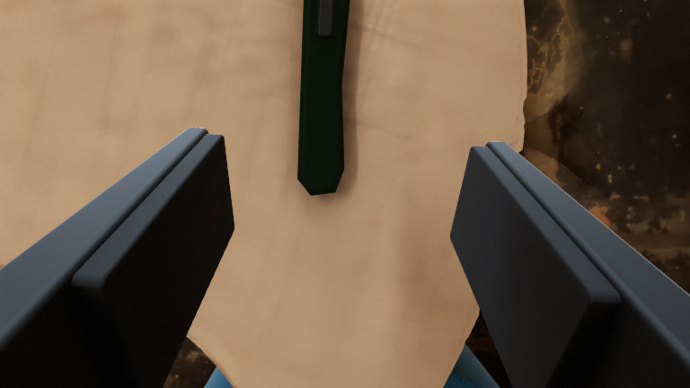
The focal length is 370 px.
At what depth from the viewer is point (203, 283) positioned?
6.2 centimetres

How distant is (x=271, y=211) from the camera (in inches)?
7.61

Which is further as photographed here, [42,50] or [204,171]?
[42,50]

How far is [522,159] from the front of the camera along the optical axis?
0.064 metres

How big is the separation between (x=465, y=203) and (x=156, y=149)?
16.9cm

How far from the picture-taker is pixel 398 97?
0.618ft

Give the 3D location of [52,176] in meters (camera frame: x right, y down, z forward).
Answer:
(-0.151, -0.009, 0.189)

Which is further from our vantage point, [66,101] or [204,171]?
[66,101]

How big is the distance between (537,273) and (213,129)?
0.174m

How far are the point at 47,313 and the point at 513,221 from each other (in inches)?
2.17

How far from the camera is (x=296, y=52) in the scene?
0.607 ft

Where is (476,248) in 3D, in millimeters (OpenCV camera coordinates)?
(24, 10, 66)

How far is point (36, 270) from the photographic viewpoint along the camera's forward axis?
0.113 ft

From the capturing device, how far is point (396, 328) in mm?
202

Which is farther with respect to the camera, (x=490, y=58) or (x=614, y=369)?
(x=490, y=58)

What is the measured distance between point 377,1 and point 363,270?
5.47 inches

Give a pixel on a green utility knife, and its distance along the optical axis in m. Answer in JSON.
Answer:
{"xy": [327, 30], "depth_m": 0.168}

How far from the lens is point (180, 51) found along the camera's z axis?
0.184 meters
